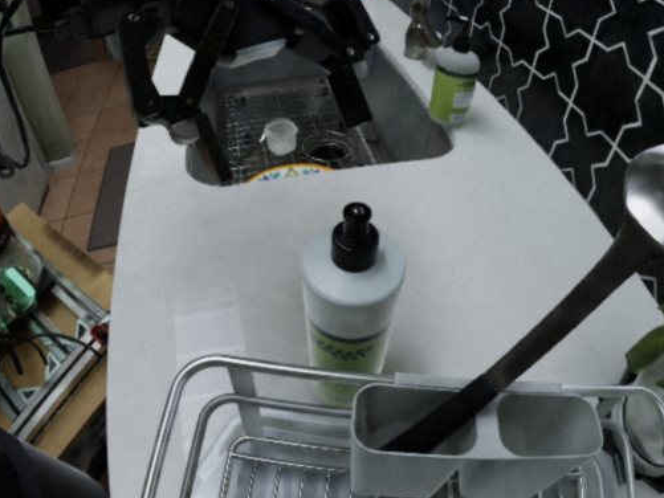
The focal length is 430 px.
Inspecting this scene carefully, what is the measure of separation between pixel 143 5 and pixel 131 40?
0.10 m

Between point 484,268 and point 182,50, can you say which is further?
point 182,50

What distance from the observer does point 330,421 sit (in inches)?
13.48

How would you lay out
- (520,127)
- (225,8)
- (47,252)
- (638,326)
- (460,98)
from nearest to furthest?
(225,8)
(638,326)
(460,98)
(520,127)
(47,252)

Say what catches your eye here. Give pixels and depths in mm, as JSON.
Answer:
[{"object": "dish rack", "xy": [243, 376], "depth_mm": 263}, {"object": "bottle", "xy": [452, 62], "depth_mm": 570}]

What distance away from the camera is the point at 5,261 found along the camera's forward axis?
22.08 inches

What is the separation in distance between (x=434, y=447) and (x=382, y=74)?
2.816 ft

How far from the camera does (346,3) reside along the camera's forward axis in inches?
9.18

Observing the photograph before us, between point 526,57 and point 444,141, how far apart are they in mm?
204

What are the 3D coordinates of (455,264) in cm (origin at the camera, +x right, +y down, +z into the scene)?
(13.9, 1.7, 47.0)

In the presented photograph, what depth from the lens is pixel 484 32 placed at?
710mm

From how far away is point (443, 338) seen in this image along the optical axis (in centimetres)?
40.8

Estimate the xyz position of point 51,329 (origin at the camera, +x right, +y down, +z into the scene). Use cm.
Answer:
(-46.4, 12.6, 59.3)

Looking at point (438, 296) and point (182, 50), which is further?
point (182, 50)

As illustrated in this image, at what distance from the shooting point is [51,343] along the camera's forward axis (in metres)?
0.58

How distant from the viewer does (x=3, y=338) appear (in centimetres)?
53.9

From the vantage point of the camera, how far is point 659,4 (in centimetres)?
33.0

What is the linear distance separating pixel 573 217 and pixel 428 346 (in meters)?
0.30
